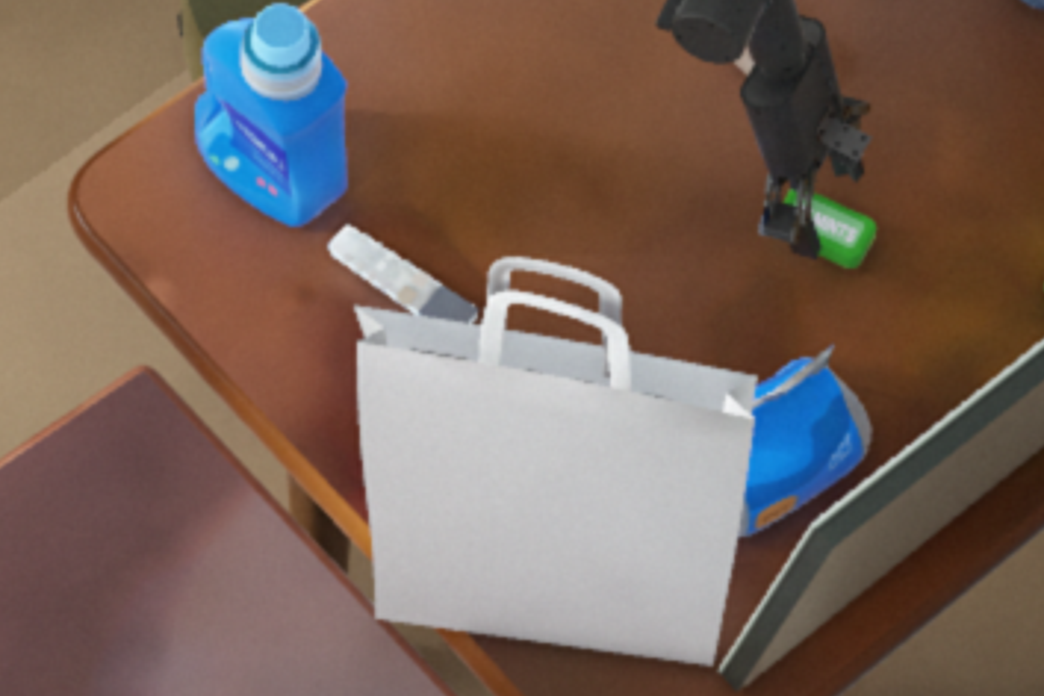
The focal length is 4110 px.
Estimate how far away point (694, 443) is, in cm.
303.7
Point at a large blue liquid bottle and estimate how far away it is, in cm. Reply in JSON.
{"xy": [275, 128], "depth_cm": 334.0}
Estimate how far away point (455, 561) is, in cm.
320.7
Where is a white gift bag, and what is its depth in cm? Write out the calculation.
Location: (570, 464)
Opposite edges: (360, 426), (745, 480)
Size in the image = sqrt((745 - 360)**2 + (480 - 426)**2) = 389 px
Physical size ~ 29.3 cm
Distance = focal length * physical size / size in the image = 4110 * 29.3 / 389 = 309.6 cm
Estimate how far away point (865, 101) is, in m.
3.429
